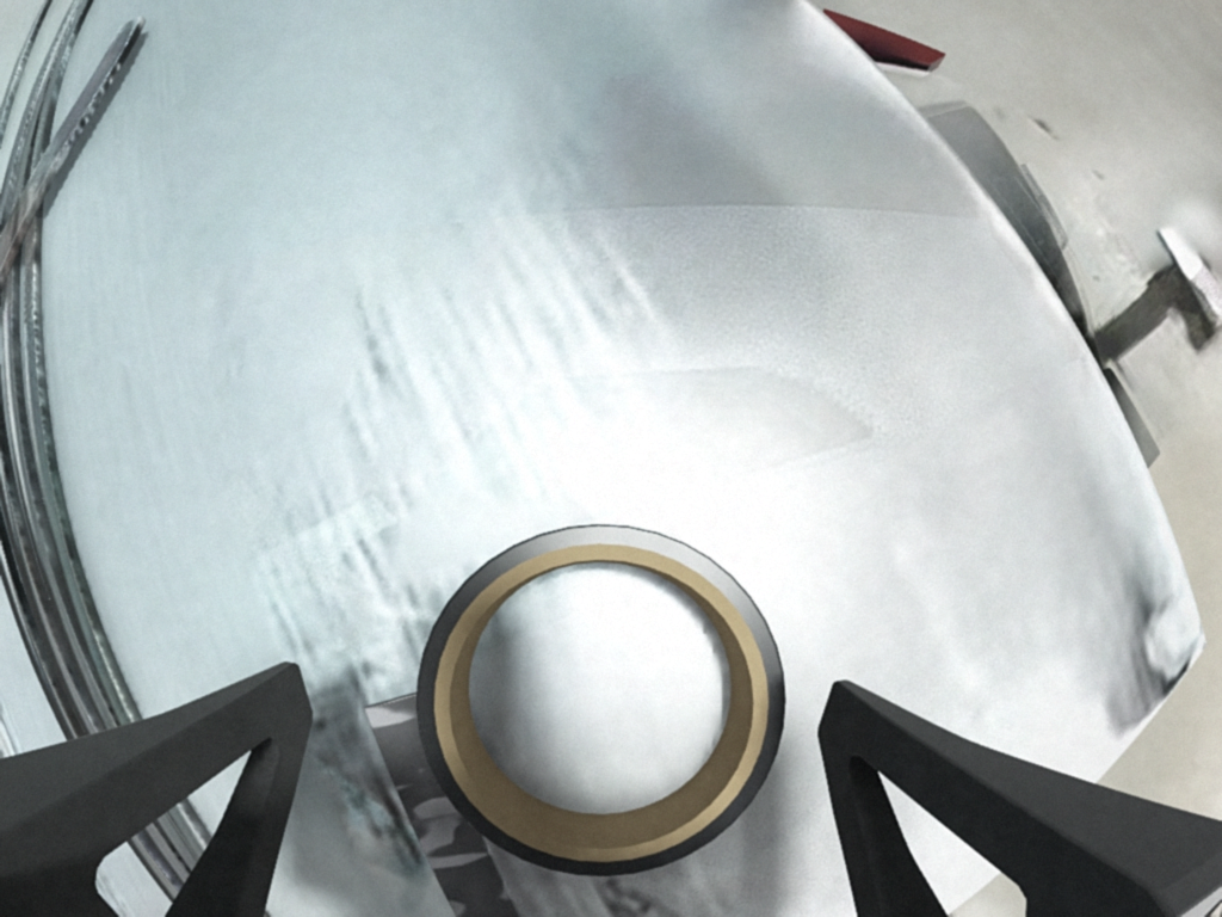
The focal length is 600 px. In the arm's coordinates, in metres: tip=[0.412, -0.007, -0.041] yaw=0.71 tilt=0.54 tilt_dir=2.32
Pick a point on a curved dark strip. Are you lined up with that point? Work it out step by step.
Curved dark strip: pixel (63, 616)
Where the gripper would land: (571, 672)
Gap right in the image ~ -0.170 m
Gap up in the image ~ -0.004 m
Image right, in the arm's axes = (cos(yaw), sin(yaw)) = (cos(0.71), sin(0.71)) = (0.758, 0.652)
Image up, in the arm's axes = (-sin(yaw), cos(yaw)) = (-0.652, 0.758)
Move = gap right * image right + gap up * image up = -0.170 * (0.758, 0.652) + (-0.004) * (-0.652, 0.758) = (-0.126, -0.114) m
Goal = tip + move = (0.412, -0.007) + (-0.126, -0.114) = (0.286, -0.121) m
Distance to move = sqrt((-0.126)**2 + (-0.114)**2) = 0.170 m
Lined up (within 0.02 m)? 0.170 >= 0.02, so no
